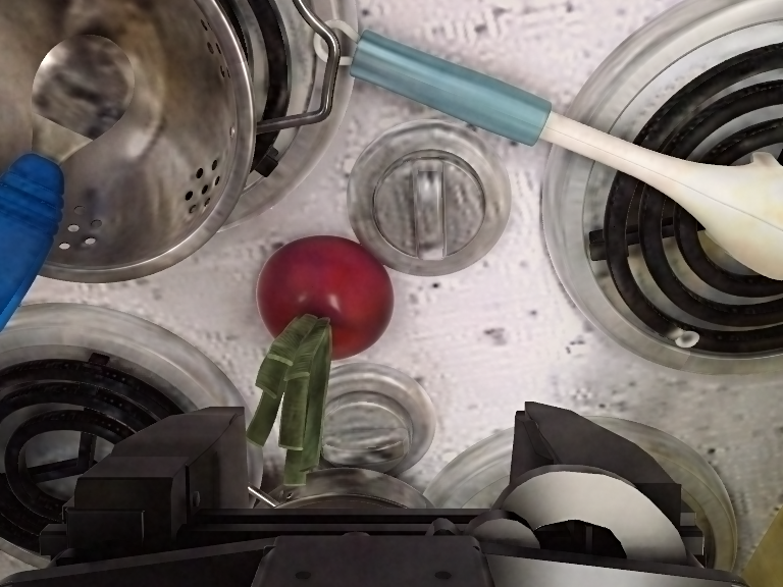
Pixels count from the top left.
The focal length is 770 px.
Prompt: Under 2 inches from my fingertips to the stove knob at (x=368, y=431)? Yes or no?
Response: no

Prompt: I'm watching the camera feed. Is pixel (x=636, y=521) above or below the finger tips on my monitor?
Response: below

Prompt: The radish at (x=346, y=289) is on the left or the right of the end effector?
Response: left

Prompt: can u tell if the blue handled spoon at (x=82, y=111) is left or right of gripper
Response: left

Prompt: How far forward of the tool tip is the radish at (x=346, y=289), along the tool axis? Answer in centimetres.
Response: 9.7 centimetres

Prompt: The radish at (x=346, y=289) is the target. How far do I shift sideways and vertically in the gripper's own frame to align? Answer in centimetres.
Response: 1.3 centimetres left / 2.7 centimetres up

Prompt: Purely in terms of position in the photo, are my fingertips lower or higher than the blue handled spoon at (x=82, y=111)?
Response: lower

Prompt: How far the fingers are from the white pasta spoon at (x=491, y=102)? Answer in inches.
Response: 4.4 inches

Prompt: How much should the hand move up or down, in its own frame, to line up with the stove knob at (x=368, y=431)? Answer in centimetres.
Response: 2.9 centimetres down

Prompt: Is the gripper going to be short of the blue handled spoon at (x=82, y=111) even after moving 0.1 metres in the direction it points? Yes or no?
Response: no

